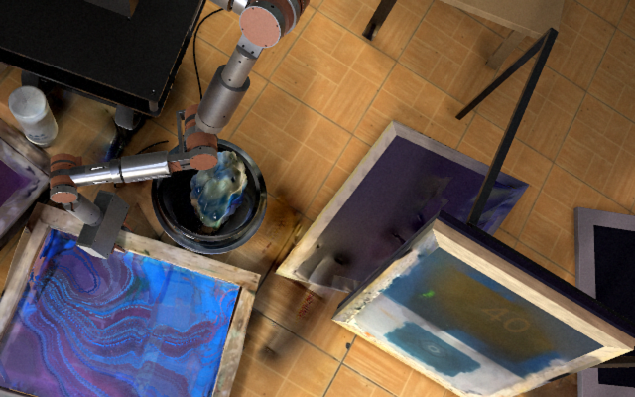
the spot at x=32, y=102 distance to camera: 1.6 meters
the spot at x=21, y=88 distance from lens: 1.6 meters
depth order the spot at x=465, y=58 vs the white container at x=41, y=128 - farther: the spot at x=465, y=58
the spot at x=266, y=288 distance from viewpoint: 1.8 meters
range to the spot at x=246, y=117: 2.0 meters
